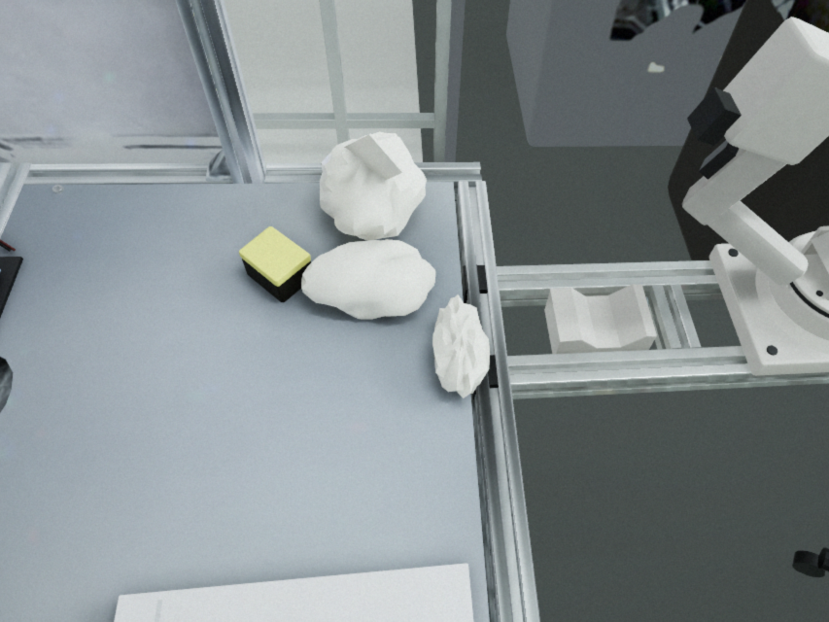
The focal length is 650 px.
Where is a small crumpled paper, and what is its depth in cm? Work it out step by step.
Location: (463, 339)
Endpoints: (433, 349), (488, 343)
Span in pixels = √((488 - 433)² + (349 - 343)²) = 55 px
True span ≈ 4.6 cm
Depth = focal length · true span / span in pixels = 650 · 4.6 / 55 = 54.4 cm
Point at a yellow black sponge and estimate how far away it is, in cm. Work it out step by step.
Location: (268, 253)
Endpoints: (258, 283), (292, 242)
Span in pixels = √((292 - 258)² + (283 - 242)²) = 53 px
True span ≈ 5.1 cm
Depth = focal length · true span / span in pixels = 650 · 5.1 / 53 = 62.5 cm
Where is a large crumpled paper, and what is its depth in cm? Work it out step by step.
Location: (376, 201)
Endpoints: (341, 143), (400, 232)
Span in pixels = √((400 - 341)² + (232 - 143)²) = 107 px
True span ≈ 9.9 cm
Depth = focal length · true span / span in pixels = 650 · 9.9 / 107 = 60.1 cm
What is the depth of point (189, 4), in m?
0.52
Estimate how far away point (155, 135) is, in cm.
67.9
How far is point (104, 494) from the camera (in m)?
0.49
